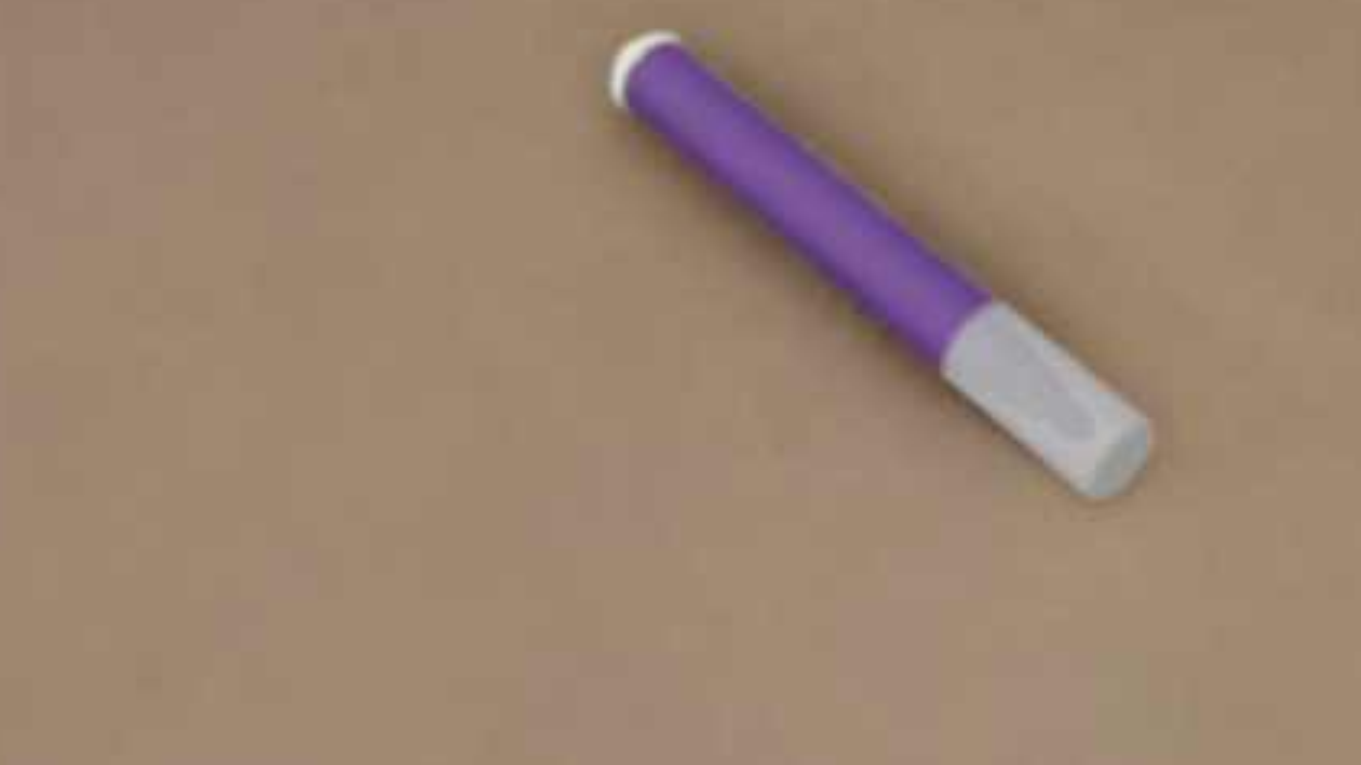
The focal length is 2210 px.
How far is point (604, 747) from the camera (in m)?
0.337
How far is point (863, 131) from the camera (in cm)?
42.9
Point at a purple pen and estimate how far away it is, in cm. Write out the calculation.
Pixel: (721, 147)
Edges: (769, 226), (824, 159)
Size in the image = sqrt((824 - 769)^2 + (226 - 159)^2) = 87 px
Actual size ≈ 1.6 cm
Distance from the camera = focal length * actual size / size in the image = 2210 * 1.6 / 87 = 40.6 cm
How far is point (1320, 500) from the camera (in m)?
0.365
